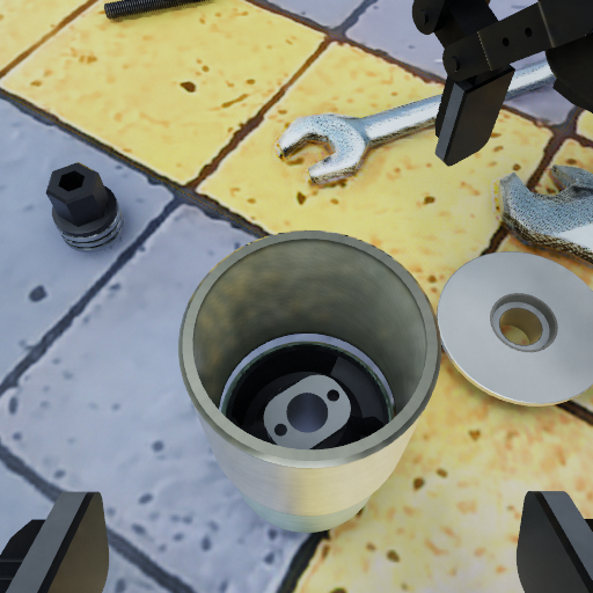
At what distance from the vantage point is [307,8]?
1.372ft

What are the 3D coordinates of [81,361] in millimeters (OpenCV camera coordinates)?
(-99, 30, 292)

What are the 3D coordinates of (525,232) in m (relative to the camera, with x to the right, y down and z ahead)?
(0.115, -0.032, 0.318)

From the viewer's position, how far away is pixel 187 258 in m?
0.320

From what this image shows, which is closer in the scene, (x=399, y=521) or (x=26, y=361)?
(x=399, y=521)

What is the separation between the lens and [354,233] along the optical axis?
1.075 feet

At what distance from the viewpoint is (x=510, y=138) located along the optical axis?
36.0 cm

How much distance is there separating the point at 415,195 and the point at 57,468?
0.221 meters

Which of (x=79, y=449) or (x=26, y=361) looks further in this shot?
(x=26, y=361)

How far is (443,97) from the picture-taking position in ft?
0.748

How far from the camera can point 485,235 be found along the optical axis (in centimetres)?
32.7

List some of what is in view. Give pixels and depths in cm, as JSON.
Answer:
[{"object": "silver adjustable wrench", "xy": [522, 207], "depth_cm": 32.1}, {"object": "metal sleeve", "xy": [254, 315], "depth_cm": 20.9}, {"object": "black hex fitting", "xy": [97, 219], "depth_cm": 31.0}, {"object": "silver disc", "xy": [470, 320], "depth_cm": 27.8}]

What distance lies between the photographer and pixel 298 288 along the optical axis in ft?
0.673

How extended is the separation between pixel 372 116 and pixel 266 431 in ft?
0.694

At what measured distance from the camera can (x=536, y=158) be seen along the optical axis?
0.353m

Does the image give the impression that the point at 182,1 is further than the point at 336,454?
Yes

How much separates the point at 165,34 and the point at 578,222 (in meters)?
0.277

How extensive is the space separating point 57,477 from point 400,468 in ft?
0.475
